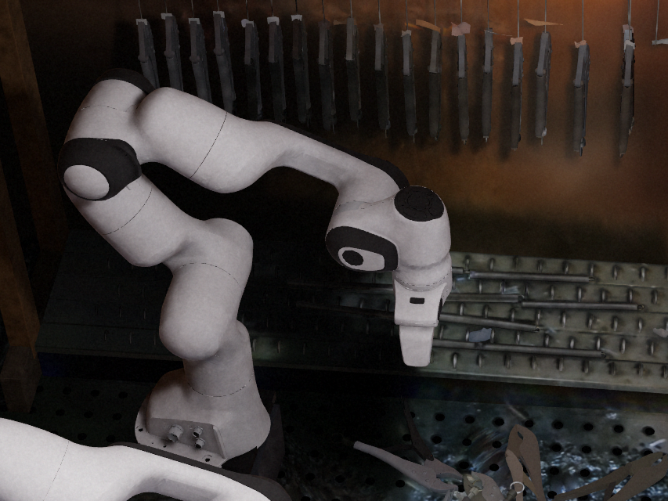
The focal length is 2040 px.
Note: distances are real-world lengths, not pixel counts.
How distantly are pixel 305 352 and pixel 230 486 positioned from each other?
3.287 ft

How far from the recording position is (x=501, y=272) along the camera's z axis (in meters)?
3.647

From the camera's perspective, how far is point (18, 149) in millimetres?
3583

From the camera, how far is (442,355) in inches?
139.29

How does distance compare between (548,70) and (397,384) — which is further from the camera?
(397,384)

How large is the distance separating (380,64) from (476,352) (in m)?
0.553

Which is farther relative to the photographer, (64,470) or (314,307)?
(314,307)

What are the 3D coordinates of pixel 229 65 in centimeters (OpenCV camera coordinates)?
(-17.4, -31.0, 341.4)

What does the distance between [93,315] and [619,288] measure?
93.9cm

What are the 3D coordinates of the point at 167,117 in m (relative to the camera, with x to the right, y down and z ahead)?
(-0.232, -0.186, 2.851)

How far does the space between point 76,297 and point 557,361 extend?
2.874 ft

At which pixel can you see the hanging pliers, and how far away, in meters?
(275, 50), 3.348 meters

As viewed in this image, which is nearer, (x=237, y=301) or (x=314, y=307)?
(x=237, y=301)

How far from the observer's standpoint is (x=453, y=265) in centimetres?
368.9

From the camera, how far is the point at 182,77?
3.457 metres

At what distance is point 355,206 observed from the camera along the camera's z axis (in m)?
2.939

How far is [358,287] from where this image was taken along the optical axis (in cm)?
365.2

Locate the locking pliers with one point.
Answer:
(524, 453)

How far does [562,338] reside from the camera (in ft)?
11.645
